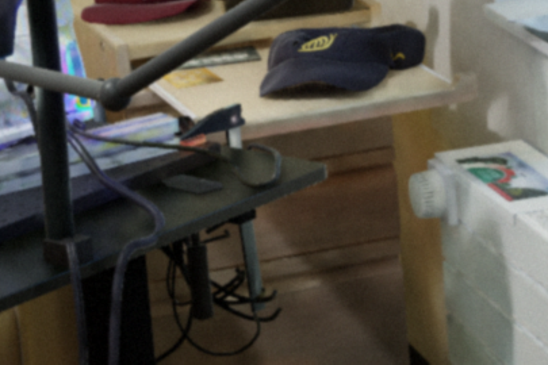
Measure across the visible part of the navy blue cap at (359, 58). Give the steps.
True size ≈ 21.4 cm
Edges: (268, 63), (424, 55)
Size in the image = √((424 − 268)² + (63 − 55)²) = 156 px
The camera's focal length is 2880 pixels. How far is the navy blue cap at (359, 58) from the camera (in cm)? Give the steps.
Depth = focal length × true size / size in the image = 2880 × 21.4 / 156 = 395.1 cm
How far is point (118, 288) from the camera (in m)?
3.07
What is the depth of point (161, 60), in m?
2.57
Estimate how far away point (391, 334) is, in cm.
423.2
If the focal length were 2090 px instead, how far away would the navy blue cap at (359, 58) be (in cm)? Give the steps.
Depth = focal length × true size / size in the image = 2090 × 21.4 / 156 = 286.7 cm
